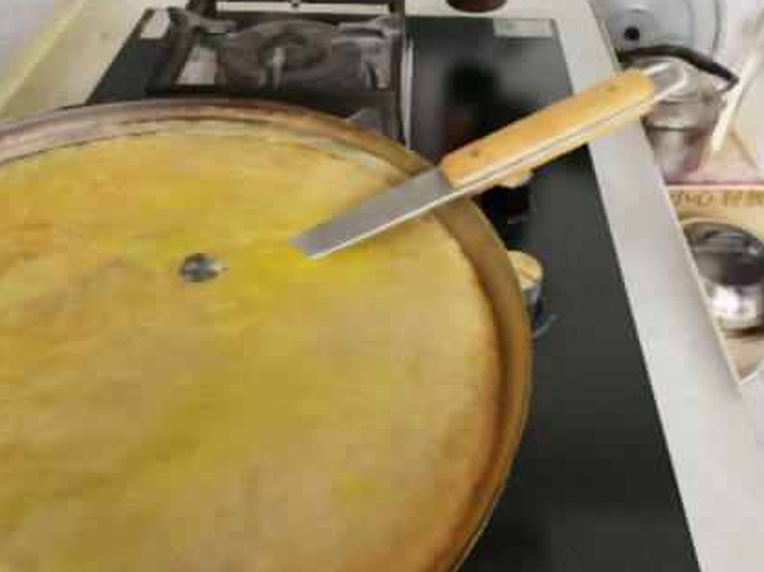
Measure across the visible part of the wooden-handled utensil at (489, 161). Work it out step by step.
Real size ≈ 2.2 cm
Edges: (479, 139), (499, 183)
Apparent size = √((499 - 479)² + (183 - 139)²) = 48 px
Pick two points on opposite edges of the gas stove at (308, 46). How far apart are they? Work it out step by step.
Real size ≈ 21.2 cm
Edges: (170, 21), (402, 64)
Apparent size = √((402 - 170)² + (64 - 21)²) = 236 px
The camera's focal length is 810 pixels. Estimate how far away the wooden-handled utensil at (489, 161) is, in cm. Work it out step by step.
Distance from the camera = focal length · real size / apparent size = 810 · 2.2 / 48 = 37.1 cm
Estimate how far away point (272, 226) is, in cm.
37.3
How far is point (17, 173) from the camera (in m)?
0.400
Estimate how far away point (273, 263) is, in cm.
35.4
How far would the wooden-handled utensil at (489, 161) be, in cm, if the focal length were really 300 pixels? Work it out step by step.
Distance from the camera = focal length · real size / apparent size = 300 · 2.2 / 48 = 13.8 cm
